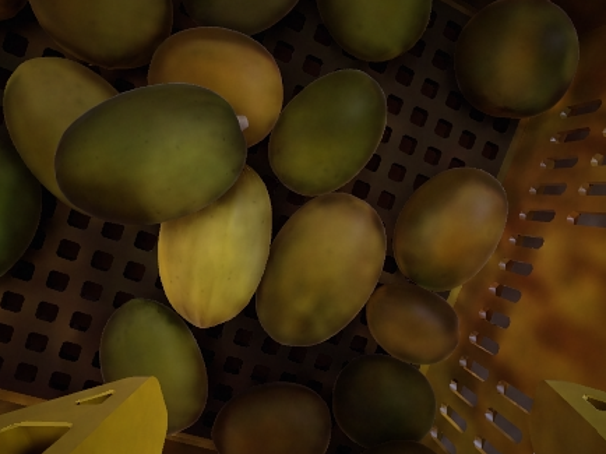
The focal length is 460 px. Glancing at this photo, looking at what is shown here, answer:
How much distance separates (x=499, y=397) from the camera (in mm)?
237

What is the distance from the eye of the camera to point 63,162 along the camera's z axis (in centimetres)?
18.8

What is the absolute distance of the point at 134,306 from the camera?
0.811ft

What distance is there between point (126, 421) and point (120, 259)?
8.14 inches

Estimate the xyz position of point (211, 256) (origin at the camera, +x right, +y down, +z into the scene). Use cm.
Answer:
(-4.4, 1.5, 22.4)

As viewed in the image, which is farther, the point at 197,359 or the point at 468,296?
the point at 468,296

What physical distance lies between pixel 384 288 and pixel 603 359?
120mm

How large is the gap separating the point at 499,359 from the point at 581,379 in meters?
0.055

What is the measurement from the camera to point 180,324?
252mm

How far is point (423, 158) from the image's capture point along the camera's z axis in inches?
12.15

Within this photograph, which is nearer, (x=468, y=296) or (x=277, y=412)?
(x=277, y=412)

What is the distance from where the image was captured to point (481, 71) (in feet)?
0.843

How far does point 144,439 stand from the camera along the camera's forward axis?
8.5 cm

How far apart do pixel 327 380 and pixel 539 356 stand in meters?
0.134

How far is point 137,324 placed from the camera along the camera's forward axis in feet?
0.788

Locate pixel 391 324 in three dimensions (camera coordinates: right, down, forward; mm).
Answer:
(53, 59, 267)

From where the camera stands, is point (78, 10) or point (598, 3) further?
point (598, 3)

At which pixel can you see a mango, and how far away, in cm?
[429, 228], 26.0 cm
